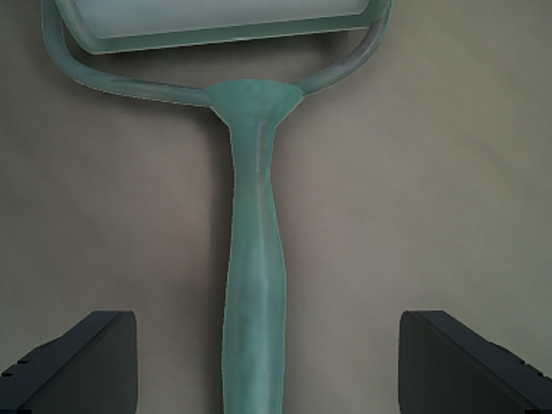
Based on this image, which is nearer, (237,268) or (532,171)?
(237,268)

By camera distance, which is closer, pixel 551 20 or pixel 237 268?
pixel 237 268

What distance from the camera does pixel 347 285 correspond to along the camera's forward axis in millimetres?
151

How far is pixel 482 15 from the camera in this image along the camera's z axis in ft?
0.555

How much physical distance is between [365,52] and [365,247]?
0.217 feet

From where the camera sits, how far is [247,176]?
0.449 ft

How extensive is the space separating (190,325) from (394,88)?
11.5 centimetres

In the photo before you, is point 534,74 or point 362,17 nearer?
point 362,17

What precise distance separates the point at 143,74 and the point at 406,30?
102mm

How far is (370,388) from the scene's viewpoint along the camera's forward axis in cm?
14.6

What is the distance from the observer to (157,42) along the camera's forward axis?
0.155 meters

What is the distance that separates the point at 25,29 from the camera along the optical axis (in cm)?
15.9

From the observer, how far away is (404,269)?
0.153 metres

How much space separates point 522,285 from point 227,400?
0.357ft

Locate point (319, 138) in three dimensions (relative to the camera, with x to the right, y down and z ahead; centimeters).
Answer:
(1.6, -2.5, 15.8)

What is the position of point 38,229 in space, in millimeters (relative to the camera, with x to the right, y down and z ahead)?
(-85, 8, 148)

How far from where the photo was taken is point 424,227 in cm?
15.5
